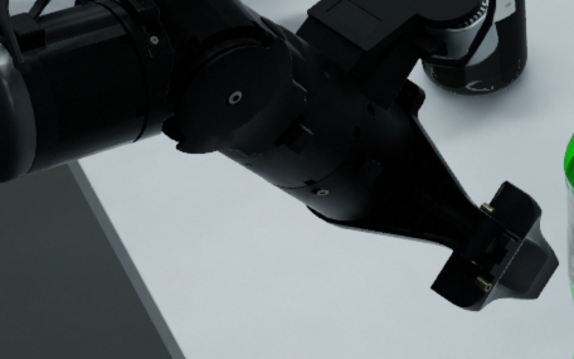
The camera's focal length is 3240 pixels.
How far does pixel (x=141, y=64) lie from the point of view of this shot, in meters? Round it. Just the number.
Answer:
1.2
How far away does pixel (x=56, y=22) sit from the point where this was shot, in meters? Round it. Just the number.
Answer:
1.2
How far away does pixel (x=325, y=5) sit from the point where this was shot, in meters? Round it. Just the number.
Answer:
1.4
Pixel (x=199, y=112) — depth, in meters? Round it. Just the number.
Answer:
1.3
